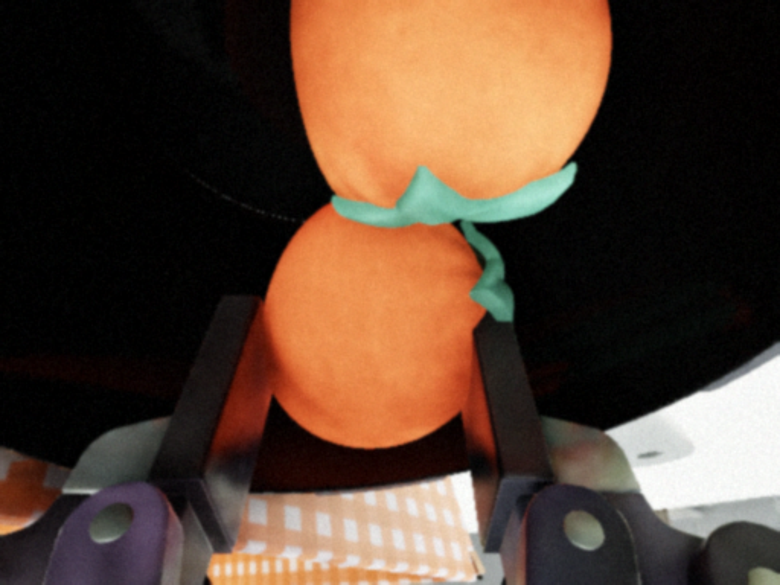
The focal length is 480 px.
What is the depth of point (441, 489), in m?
0.178
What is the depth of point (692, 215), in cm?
8.0
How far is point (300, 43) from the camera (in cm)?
6.4
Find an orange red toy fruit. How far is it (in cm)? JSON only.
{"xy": [345, 335], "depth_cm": 7.7}
